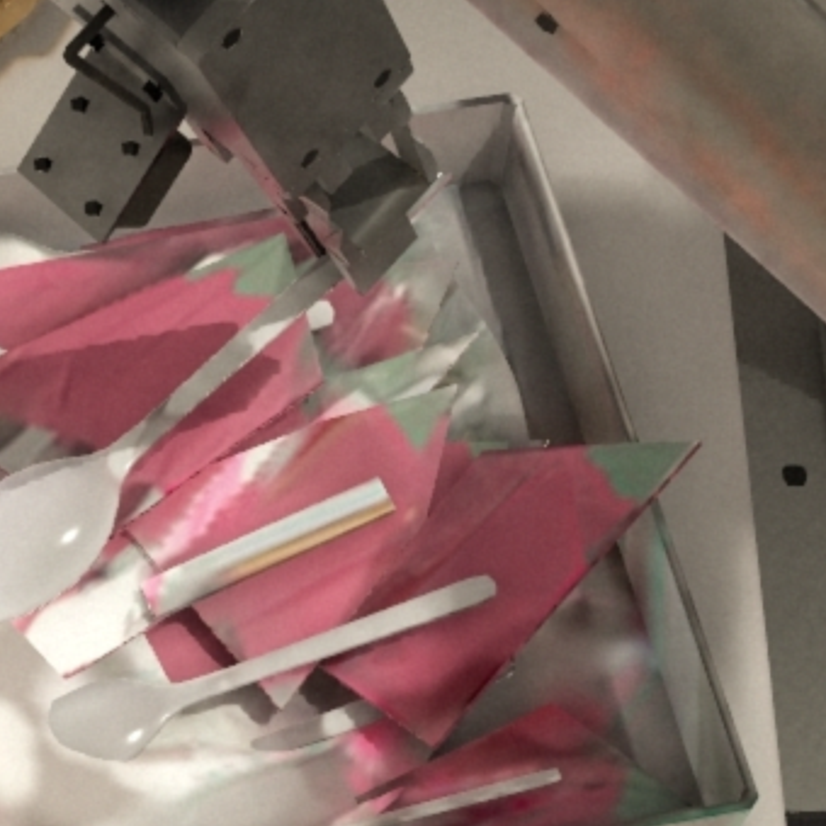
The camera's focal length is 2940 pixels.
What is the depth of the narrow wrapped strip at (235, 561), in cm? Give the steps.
Actual size ≈ 7.4 cm
Edge pixels: (146, 602), (388, 493)
Apparent size = √((388 - 146)² + (602 - 493)²) = 265 px
Depth = focal length · actual size / apparent size = 2940 · 7.4 / 265 = 82.1 cm
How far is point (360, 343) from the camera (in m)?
0.858
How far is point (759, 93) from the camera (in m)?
0.441
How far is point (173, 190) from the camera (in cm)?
88.4
